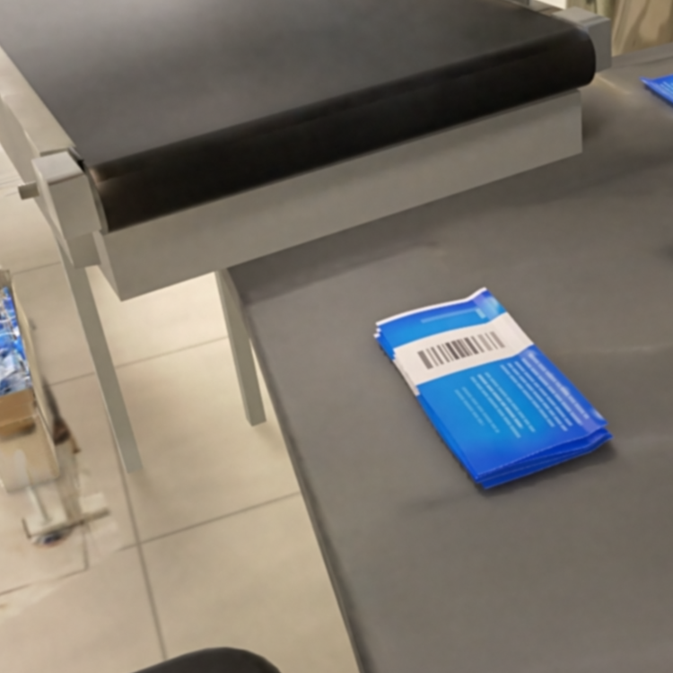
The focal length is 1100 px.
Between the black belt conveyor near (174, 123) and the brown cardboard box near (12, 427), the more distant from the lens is the brown cardboard box.
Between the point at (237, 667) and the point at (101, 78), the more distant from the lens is the point at (237, 667).
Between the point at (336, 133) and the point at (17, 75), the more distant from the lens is the point at (17, 75).
